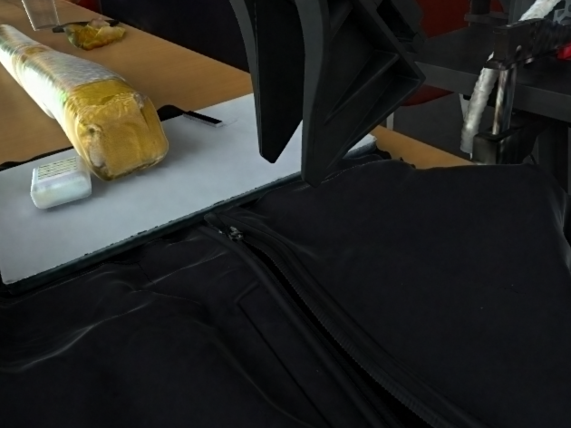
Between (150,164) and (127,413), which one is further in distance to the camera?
(150,164)

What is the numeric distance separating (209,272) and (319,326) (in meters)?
0.068

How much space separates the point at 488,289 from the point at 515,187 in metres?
0.077

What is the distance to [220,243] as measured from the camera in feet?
1.033

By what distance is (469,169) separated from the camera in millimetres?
314

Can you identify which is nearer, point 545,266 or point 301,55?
point 545,266

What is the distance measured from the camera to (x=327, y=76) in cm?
25.0

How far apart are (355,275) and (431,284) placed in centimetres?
4.0

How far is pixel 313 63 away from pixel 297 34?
0.061 metres

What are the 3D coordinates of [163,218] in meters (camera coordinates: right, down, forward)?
(-0.085, 0.003, 0.351)

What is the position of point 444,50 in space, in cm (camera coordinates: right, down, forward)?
(16.1, -16.5, 51.9)

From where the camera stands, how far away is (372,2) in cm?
22.5

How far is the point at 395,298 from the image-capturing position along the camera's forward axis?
0.824ft

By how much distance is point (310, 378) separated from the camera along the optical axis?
0.732 ft

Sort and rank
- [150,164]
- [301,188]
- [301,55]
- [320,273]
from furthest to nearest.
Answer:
[150,164] → [301,188] → [301,55] → [320,273]

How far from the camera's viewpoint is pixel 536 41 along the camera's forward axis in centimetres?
40.3

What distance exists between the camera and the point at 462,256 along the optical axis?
0.265m

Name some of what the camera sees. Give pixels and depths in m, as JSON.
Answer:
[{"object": "long white roll", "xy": [109, 135], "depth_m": 0.389}, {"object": "yellow wrapper", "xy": [83, 40], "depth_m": 0.984}]
